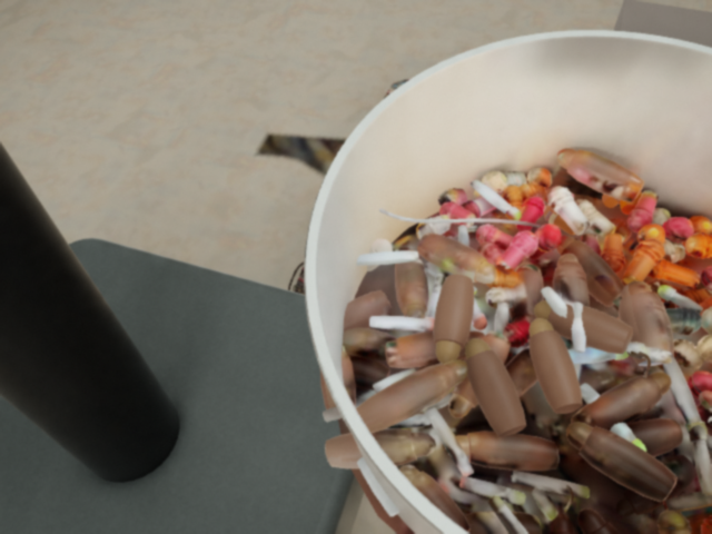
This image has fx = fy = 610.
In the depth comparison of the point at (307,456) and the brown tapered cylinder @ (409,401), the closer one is the brown tapered cylinder @ (409,401).
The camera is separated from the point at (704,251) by 237mm.
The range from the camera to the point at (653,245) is 236mm.
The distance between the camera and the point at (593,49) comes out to 220mm.
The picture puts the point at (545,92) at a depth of 239mm.
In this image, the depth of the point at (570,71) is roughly 230mm.
